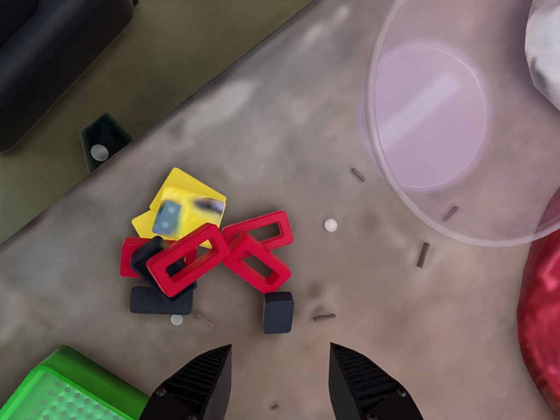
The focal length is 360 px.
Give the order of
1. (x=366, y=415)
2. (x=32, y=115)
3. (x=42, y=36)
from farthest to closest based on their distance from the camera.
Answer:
(x=32, y=115)
(x=42, y=36)
(x=366, y=415)

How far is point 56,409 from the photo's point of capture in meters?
0.237

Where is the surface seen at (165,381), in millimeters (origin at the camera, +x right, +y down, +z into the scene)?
(-47, 71, 149)

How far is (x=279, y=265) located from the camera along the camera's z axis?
0.243 m

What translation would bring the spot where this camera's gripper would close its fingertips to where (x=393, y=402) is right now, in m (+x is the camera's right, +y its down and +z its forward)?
(0.043, -0.007, -0.052)

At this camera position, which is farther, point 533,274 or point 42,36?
point 42,36

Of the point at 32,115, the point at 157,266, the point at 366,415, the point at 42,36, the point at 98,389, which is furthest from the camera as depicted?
the point at 32,115

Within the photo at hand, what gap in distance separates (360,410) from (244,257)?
5.25 inches

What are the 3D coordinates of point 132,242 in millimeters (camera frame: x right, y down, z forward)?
(-92, 20, 224)

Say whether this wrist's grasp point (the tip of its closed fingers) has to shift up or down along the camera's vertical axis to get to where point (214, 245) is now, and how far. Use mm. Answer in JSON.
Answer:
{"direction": "up", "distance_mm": 58}

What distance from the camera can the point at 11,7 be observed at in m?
0.599

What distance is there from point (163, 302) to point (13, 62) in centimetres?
66.7

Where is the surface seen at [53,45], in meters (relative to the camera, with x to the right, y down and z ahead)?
(-0.428, -0.312, 0.679)

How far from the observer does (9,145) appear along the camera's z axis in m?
0.785

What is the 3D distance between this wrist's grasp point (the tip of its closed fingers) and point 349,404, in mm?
52

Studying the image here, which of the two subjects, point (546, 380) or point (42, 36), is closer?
point (546, 380)

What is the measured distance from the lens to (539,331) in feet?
0.925

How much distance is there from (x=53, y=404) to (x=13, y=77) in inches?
26.09

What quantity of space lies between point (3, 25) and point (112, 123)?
0.778 ft

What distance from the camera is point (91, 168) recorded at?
775 mm

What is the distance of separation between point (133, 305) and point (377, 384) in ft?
0.534

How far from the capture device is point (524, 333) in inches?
11.64

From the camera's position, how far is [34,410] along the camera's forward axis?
0.235m

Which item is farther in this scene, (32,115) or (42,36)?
(32,115)

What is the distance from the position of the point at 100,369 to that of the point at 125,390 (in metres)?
0.022

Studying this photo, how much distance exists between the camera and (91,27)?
72.4 cm

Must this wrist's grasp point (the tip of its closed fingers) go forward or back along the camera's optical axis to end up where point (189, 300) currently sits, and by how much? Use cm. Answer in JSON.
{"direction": "forward", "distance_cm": 5.5}
